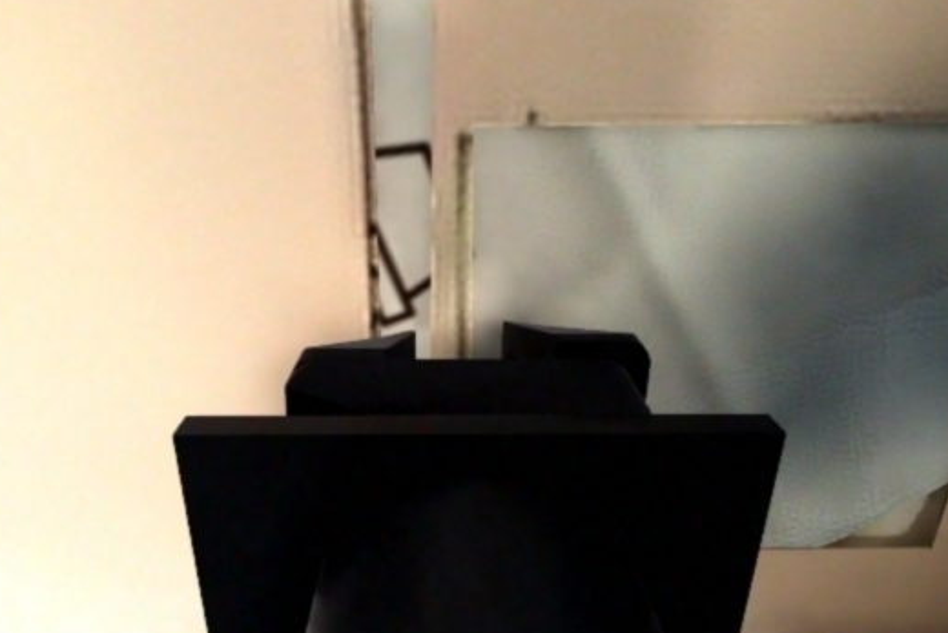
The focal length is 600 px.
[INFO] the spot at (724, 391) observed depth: 0.23 m.
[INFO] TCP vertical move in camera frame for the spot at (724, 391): Down.
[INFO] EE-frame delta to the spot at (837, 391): Right 0.14 m; down 0.03 m; forward 0.01 m.
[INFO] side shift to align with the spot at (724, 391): Right 0.10 m.
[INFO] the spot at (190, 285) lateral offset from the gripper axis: Left 0.10 m.
